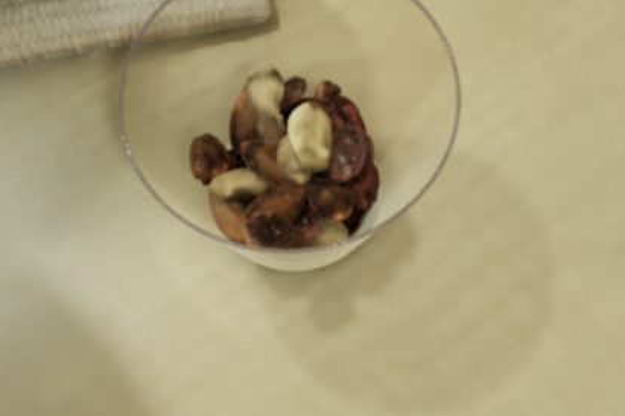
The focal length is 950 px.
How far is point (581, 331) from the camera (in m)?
0.293
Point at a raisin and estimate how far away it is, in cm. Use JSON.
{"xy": [348, 169], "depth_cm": 27.8}
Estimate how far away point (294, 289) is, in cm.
29.9
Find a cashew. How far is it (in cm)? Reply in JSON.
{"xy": [227, 182], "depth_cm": 27.8}
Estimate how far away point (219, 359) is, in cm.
29.1
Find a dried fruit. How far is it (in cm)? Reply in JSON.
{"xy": [207, 149], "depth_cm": 28.2}
